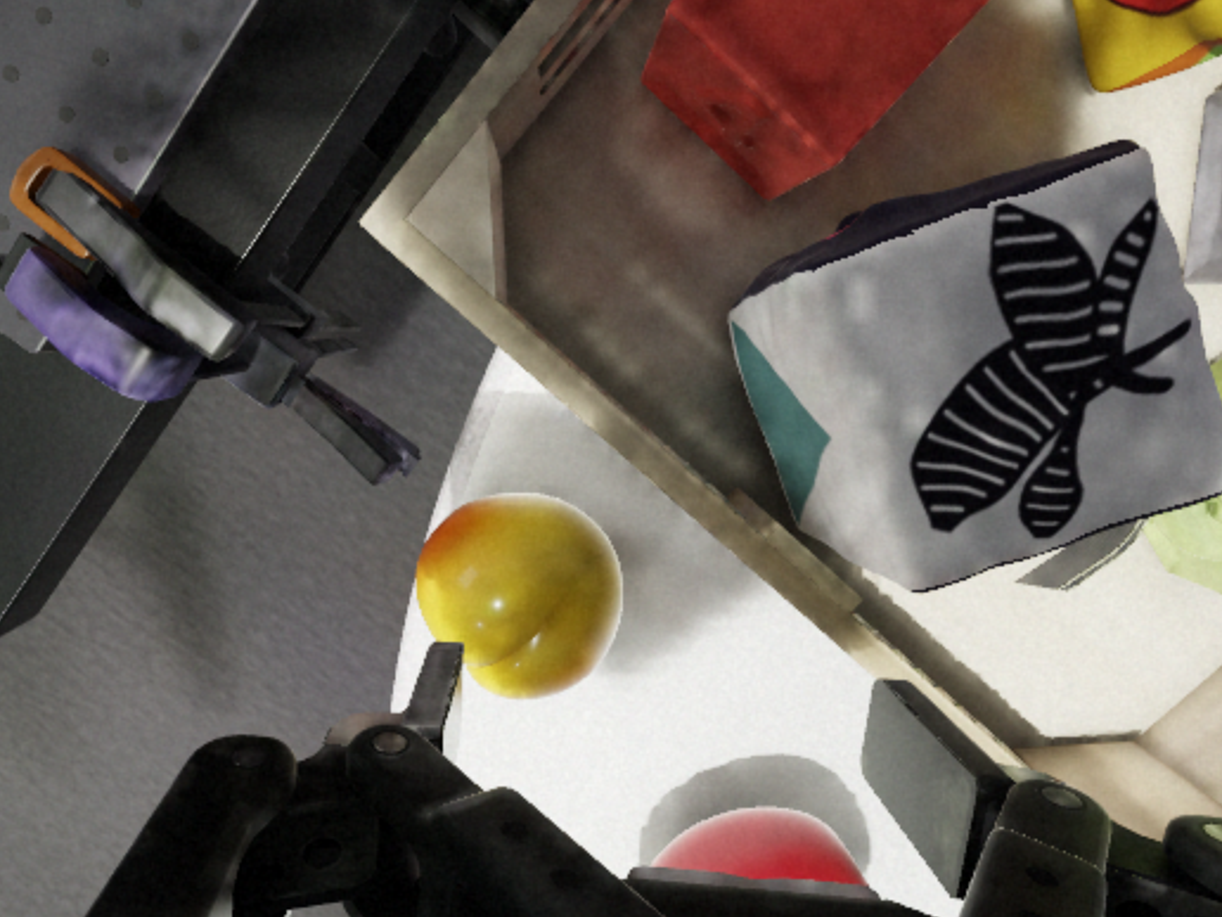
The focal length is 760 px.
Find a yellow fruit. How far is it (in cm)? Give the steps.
Position in the image: (477, 572)
Edges: (447, 514), (599, 665)
Size in pixels = √((599 − 447)² + (665 − 514)²) = 214 px
True size ≈ 6.1 cm
Distance = focal length × true size ÷ size in pixels = 760 × 6.1 ÷ 214 = 21.7 cm
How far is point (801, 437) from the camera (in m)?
0.20
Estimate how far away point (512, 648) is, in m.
0.20
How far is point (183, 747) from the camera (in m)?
1.46
